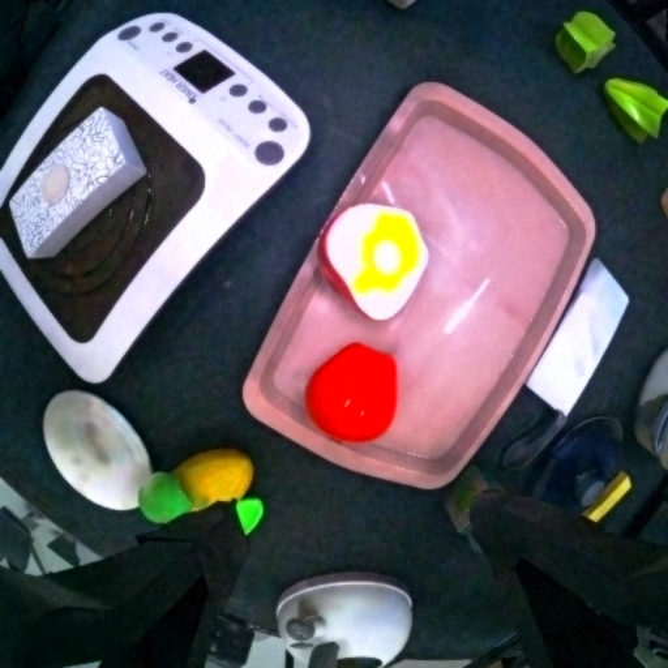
Operator: From where this photo was taken, how far away is the white plate at (98, 428) (inches)? Answer in JSON.
Robot: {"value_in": 7.3}
Operator: Range to the white toy cleaver at (599, 287) (inches)? Answer in JSON.
Robot: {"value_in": 7.2}
Operator: For this image, determine the depth of the dark blue pot lid at (556, 478). (in inches) Answer in JSON.
Robot: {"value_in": 8.1}
Operator: From the camera, how far is the halved toy apple at (365, 268) (inches)? Answer in JSON.
Robot: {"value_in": 5.7}
Operator: how far is the white plate at (98, 428) from the rectangular block at (55, 215) in real life
(in inches) Answer in JSON.
Robot: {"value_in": 5.8}
